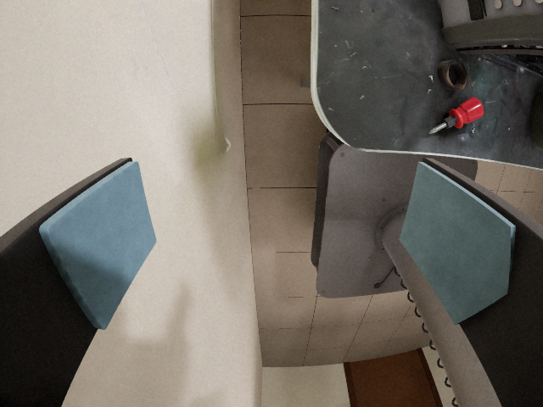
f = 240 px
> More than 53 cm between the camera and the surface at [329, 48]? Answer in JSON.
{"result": false}
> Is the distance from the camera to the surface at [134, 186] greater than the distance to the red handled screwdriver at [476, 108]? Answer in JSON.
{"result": false}
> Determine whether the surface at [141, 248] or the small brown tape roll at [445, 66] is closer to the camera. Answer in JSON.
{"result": "surface at [141, 248]"}
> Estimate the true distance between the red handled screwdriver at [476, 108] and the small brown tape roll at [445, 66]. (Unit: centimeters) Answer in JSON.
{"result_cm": 6.7}
